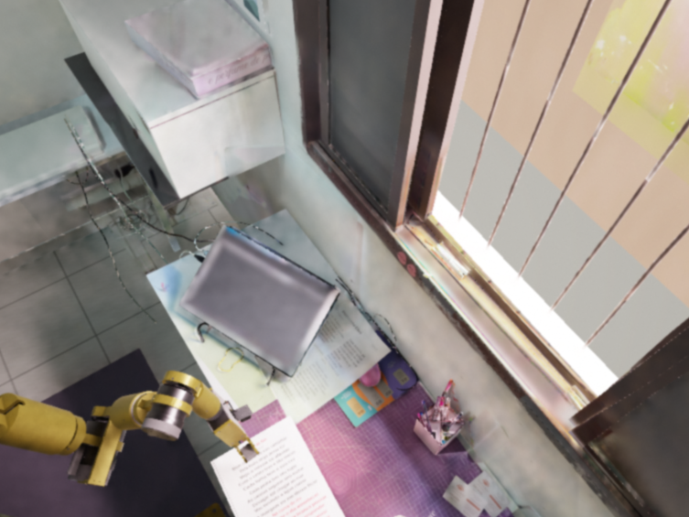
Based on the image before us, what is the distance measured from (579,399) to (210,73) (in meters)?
0.984

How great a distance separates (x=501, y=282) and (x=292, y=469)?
2.143 ft

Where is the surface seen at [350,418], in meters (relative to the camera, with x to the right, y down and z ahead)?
(0.017, 0.397, 1.348)

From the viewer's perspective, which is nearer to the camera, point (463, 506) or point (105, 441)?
point (105, 441)

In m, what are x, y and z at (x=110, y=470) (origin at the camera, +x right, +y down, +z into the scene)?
(-0.469, 0.427, 1.120)

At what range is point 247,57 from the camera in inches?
46.86

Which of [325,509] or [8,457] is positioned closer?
[325,509]

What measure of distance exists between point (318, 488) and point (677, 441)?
0.794 meters

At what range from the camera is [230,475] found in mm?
1281

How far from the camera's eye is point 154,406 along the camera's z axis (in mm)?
934

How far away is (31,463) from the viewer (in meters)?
1.995

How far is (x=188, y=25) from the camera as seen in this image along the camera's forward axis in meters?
1.238

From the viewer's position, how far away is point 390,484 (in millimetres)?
1269

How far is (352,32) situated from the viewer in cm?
95.4

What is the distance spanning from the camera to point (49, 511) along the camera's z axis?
1.912 meters

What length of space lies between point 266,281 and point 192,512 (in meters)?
1.012

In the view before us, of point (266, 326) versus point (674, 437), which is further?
point (266, 326)

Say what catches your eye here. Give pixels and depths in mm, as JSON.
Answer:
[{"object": "laptop", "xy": [282, 335], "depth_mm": 1379}, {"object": "pink box", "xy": [199, 45], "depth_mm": 1205}, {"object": "white printed card", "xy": [464, 495], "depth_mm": 1253}]
